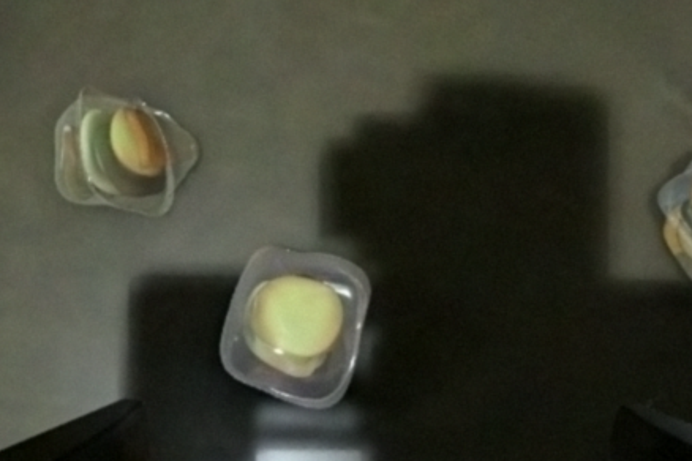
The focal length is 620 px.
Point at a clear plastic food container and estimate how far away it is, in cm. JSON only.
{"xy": [305, 316], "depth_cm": 16.6}
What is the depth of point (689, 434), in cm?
8.6
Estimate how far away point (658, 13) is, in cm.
20.3
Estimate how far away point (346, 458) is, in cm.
19.3
